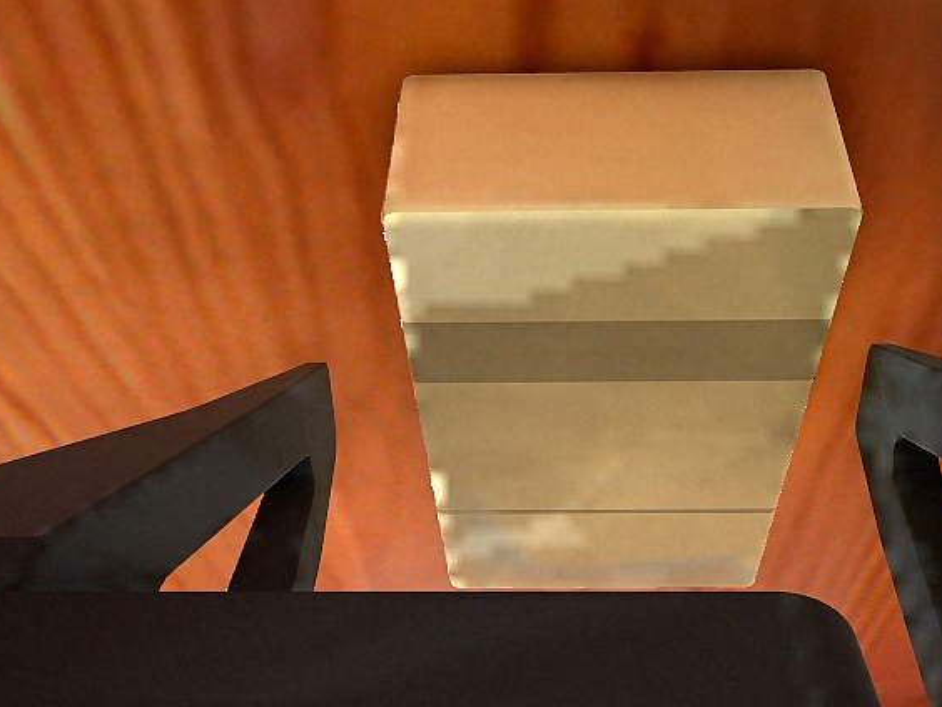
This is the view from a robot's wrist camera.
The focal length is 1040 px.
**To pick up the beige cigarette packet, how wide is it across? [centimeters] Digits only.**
5.1

